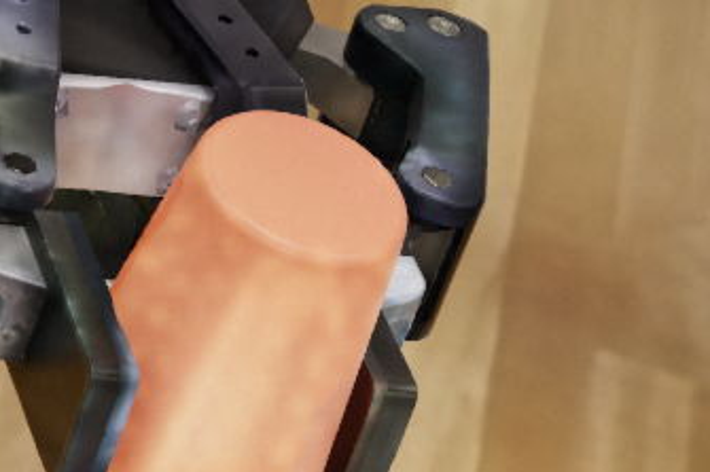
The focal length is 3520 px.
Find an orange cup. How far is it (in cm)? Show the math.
Location: (240, 458)
Endpoints: (110, 285), (357, 373)
Apparent size = √((357 − 110)² + (373 − 285)²) = 262 px
True size ≈ 3.6 cm
Distance from the camera = focal length × true size ÷ apparent size = 3520 × 3.6 ÷ 262 = 48.4 cm
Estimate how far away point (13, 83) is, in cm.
51.7
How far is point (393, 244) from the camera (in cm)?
47.0
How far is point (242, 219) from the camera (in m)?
0.46
